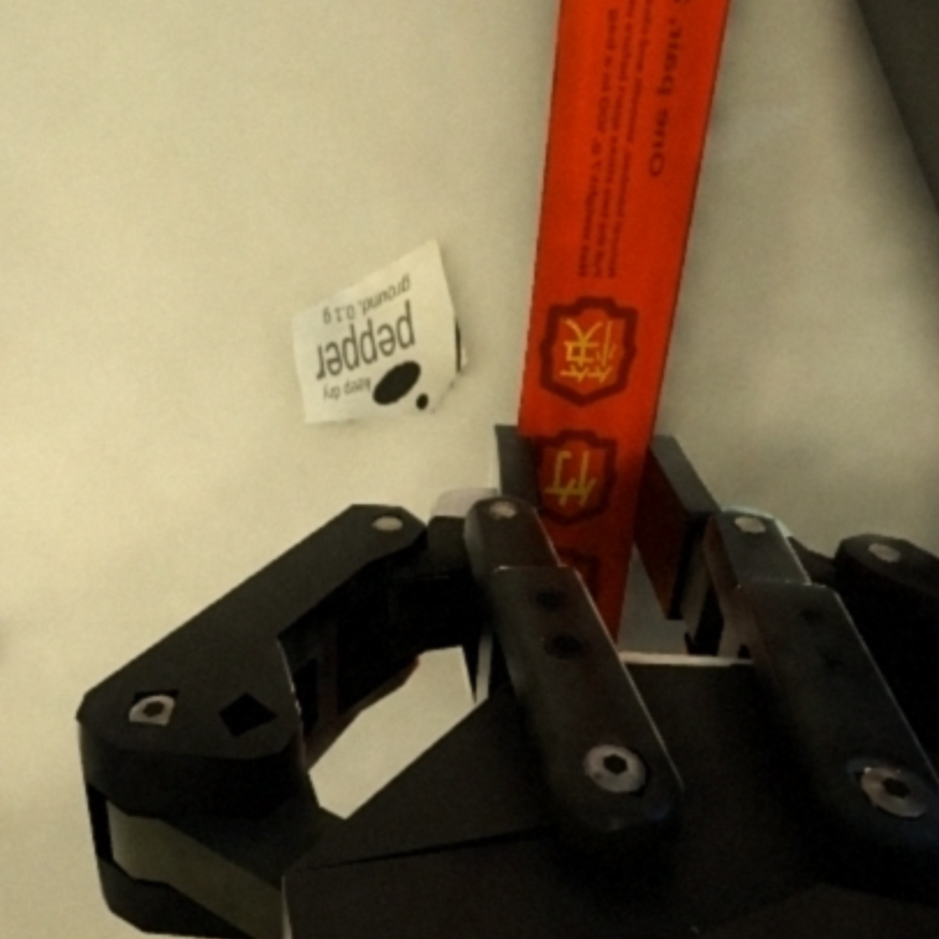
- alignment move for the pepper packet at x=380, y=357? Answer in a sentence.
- To center the pepper packet at x=380, y=357 on the tool axis, the gripper moves 4.3cm left and 1.8cm up.
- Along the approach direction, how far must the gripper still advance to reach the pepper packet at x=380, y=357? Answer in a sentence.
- The remaining forward travel before the fingers are even with the pepper packet at x=380, y=357 is 2.4cm.
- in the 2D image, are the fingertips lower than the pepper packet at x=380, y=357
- Yes.
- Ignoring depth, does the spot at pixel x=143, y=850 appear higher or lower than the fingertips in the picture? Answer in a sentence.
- In the picture, the spot at pixel x=143, y=850 appears lower than the fingertips.
